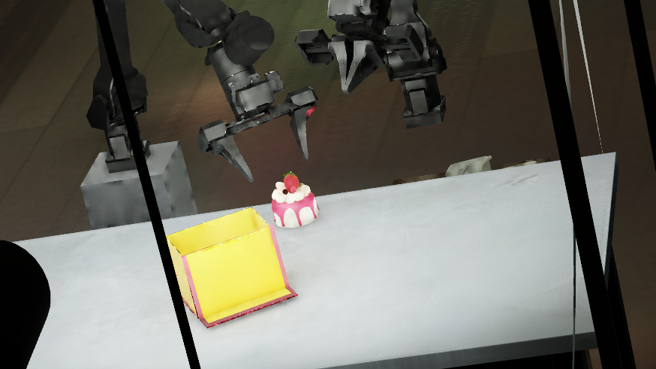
is the strawberry cake at column 285, row 206 over 0.03 m wide
Write 1 for yes and 0 for no.
Answer: 1
What's the distance from my viewpoint to the strawberry cake at column 285, row 206? Report lengths in m.
Answer: 4.05
